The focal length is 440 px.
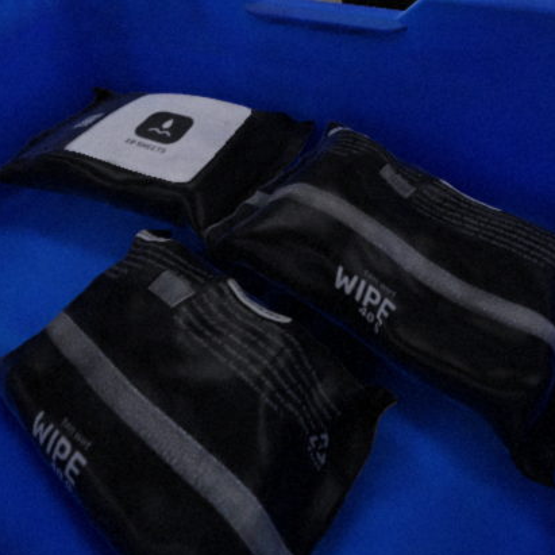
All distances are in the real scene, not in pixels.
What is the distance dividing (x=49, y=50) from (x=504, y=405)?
26.3 cm

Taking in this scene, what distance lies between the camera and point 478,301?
126 mm

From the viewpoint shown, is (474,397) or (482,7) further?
(482,7)

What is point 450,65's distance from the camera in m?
0.153

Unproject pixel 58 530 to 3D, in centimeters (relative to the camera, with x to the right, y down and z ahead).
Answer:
(-6.1, 7.1, 14.0)

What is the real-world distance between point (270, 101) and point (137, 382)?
150 mm

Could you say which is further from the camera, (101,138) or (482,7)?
(101,138)

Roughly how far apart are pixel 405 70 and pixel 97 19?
17.6cm

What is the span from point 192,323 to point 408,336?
6.2cm

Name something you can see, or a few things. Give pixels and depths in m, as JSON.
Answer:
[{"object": "black packet", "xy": [378, 274], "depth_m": 0.131}]

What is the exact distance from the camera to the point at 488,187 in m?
0.173

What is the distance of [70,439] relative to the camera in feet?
0.399

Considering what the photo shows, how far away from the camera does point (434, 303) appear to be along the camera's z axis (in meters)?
0.130

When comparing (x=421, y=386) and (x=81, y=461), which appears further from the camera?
(x=421, y=386)

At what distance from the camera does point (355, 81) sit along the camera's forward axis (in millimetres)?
181

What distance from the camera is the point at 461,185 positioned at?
0.592ft

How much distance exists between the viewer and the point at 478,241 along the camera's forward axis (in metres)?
0.134

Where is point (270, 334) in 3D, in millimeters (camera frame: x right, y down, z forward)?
(-1, 15, 125)
